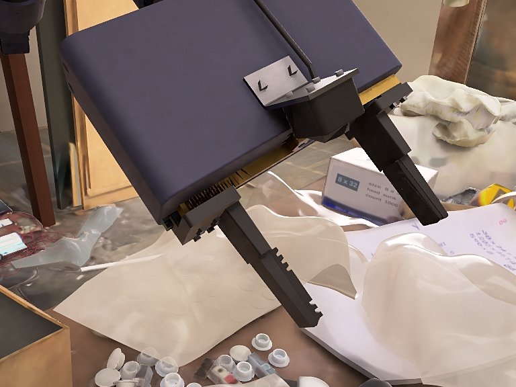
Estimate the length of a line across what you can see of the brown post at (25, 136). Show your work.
Actual size: about 8.7 cm
Endpoints: (17, 138), (39, 134)
Size in pixels = sqrt((39 - 17)^2 + (138 - 134)^2) = 22 px
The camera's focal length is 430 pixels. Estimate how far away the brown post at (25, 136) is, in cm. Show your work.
Distance = focal length * actual size / size in pixels = 430 * 8.7 / 22 = 170.0 cm
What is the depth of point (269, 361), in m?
0.308
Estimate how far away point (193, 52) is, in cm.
19.5
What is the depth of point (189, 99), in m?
0.187
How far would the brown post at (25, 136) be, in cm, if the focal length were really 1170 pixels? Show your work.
Distance = focal length * actual size / size in pixels = 1170 * 8.7 / 22 = 462.7 cm
